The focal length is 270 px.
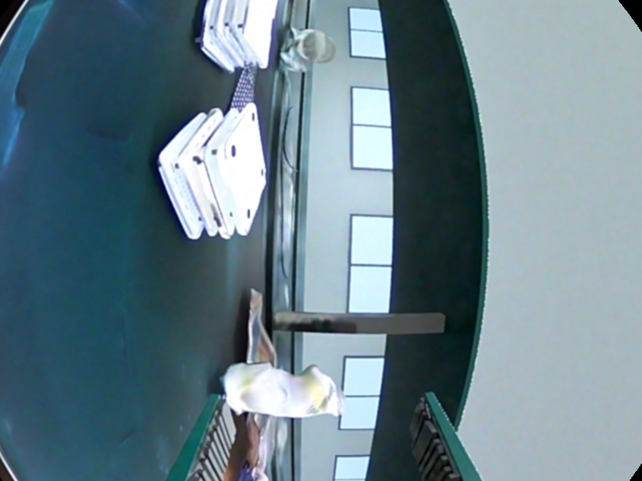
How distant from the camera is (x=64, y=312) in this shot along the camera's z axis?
4.78 inches

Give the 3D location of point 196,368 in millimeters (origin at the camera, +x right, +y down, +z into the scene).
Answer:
(-176, 180, 323)

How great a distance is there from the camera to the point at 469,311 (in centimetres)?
62.1

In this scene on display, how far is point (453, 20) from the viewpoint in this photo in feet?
1.944

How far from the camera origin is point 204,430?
0.243 ft

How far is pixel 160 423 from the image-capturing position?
8.46 inches

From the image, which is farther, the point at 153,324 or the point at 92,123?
the point at 153,324

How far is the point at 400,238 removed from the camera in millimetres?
1373

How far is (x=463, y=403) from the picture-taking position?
0.570 metres

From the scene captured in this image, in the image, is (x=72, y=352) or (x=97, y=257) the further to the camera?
(x=97, y=257)

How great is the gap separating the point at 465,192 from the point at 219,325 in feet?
2.258

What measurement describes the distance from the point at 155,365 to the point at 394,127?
1.617 m

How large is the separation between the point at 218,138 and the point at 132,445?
1.060ft

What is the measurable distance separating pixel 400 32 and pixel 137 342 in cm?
171.2

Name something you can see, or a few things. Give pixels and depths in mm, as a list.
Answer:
- white tray (251, 22): 258 mm

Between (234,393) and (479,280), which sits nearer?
(234,393)

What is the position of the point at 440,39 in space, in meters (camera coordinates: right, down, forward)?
(0.423, -0.710, 0.702)

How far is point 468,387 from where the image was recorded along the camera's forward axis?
1.873ft
